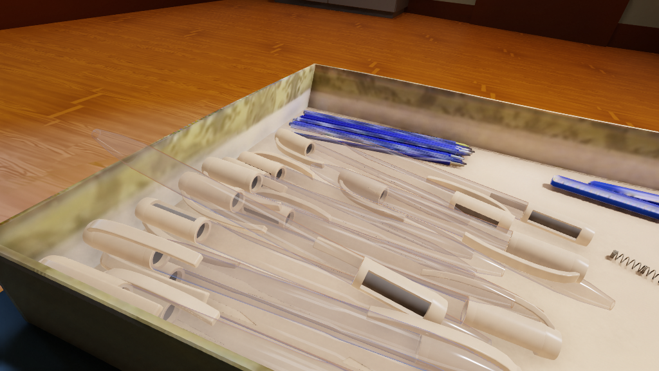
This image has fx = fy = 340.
**Question:** The empty pen barrel @ <293, 299> and the spot at <625, 326>: which is further from the camera?
Options: the empty pen barrel @ <293, 299> | the spot at <625, 326>
**Answer:** the spot at <625, 326>

**Question:** Distance of the spot at <521, 289> from the lens?
Options: 13 cm | 6 cm
**Answer:** 13 cm

**Question:** What's the range from the camera to the spot at <552, 362>?
Options: 18 cm | 11 cm
**Answer:** 11 cm

**Question:** Looking at this photo, what's the depth of the spot at <457, 336>?
Options: 19 cm | 10 cm
**Answer:** 10 cm

**Question:** For this image, is the spot at <311, 86> less than 10 cm away from the camera?
Options: No | Yes
**Answer:** No

**Question:** How far apart, point to point, are the empty pen barrel @ <293, 299> and the spot at <195, 348>?
Options: 2 cm | 3 cm
**Answer:** 3 cm

**Question:** Give me the depth of the spot at <610, 364>.
Options: 19 cm | 11 cm
**Answer:** 11 cm

**Question:** Tell me the distance from the camera to the spot at <195, 348>.
Options: 7 cm | 15 cm
**Answer:** 7 cm

